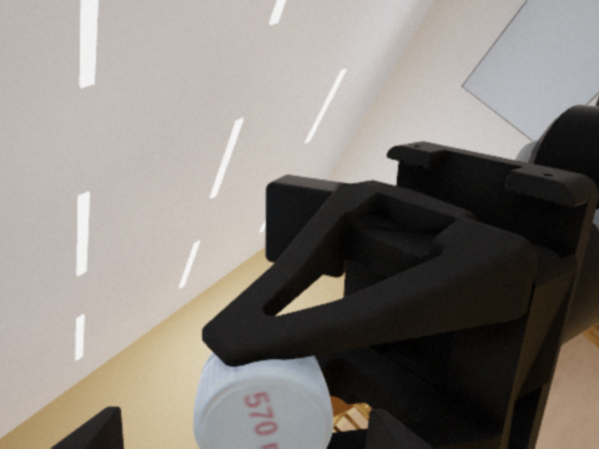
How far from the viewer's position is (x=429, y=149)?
17.1 centimetres

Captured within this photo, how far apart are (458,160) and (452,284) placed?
0.06m

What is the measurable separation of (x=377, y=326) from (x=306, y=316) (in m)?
0.02

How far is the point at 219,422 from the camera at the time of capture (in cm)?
11.3

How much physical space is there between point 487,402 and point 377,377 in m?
0.03

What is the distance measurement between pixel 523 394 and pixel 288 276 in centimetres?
8.4

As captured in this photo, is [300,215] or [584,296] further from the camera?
[300,215]

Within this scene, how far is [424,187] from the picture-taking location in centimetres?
18.0

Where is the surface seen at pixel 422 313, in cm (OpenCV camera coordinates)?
(2.9, 2.1, 12.2)

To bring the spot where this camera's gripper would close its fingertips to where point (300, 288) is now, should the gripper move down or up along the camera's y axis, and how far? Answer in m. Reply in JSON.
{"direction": "up", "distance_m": 0.027}

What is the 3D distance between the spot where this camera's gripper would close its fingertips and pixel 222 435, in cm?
0.8

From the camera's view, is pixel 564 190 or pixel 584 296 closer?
pixel 564 190

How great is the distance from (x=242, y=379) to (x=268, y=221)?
0.448ft

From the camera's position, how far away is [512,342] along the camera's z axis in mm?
140

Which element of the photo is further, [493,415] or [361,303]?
[493,415]

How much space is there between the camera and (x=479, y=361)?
14.9cm

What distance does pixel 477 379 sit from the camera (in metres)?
0.15

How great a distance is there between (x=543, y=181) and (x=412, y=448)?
0.08 metres

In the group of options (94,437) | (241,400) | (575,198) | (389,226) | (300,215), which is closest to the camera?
(94,437)

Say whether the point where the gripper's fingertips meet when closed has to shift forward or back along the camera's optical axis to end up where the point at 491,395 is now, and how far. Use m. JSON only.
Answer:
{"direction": "forward", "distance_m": 0.039}

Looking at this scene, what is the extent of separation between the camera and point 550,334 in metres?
0.15

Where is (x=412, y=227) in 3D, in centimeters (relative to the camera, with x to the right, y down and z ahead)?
(3.4, 0.1, 15.3)

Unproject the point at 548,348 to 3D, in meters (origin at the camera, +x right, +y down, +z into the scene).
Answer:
(0.073, 0.036, 0.153)

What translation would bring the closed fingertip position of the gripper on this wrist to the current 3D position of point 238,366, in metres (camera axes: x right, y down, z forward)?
(-0.002, -0.014, 0.003)

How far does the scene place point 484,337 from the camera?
0.15 m

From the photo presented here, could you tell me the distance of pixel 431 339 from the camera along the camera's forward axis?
0.628 feet

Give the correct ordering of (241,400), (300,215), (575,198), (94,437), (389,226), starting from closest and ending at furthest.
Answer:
(94,437), (241,400), (575,198), (389,226), (300,215)
